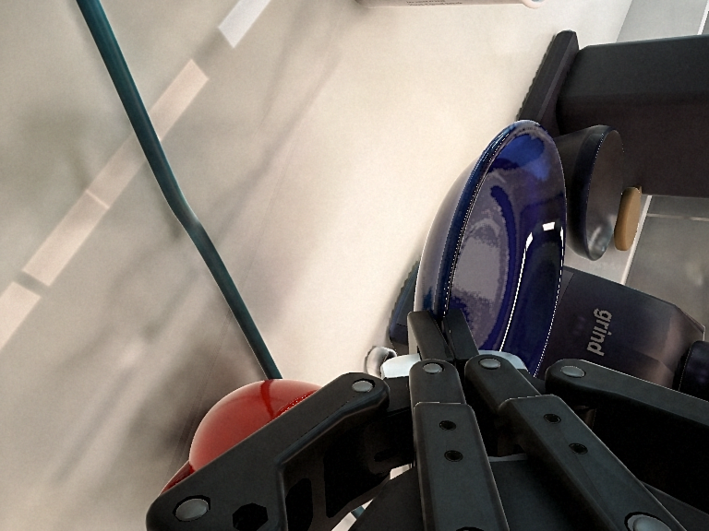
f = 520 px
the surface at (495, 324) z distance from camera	0.249 metres
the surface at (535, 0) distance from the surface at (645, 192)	0.406 metres
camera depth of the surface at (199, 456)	0.252 metres
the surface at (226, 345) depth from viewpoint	0.296 metres
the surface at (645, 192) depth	0.610 metres
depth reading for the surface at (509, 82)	0.531 metres
